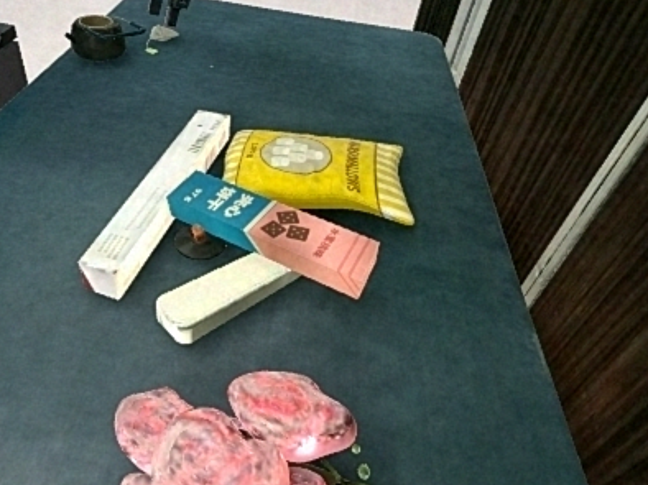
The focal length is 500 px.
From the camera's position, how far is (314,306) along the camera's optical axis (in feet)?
1.71

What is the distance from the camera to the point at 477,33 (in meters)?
1.21

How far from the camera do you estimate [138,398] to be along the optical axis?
36.1 centimetres

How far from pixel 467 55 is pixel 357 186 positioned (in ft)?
2.57

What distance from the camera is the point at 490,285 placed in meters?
0.59

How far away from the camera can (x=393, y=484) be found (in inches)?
15.88

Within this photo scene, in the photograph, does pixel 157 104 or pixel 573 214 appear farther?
pixel 573 214

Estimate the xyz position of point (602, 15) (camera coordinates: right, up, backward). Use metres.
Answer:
(0.466, 0.384, -0.891)

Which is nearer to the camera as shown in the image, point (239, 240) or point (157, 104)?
point (239, 240)

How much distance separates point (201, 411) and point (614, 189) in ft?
2.68

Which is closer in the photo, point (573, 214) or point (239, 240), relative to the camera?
point (239, 240)

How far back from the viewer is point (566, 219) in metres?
0.98

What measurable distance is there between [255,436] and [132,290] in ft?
0.74

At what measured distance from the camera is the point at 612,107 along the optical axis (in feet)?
2.90

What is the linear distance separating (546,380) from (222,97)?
610 mm

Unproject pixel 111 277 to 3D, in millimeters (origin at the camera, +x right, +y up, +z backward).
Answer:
(-202, -32, -459)

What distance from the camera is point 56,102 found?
72.0cm
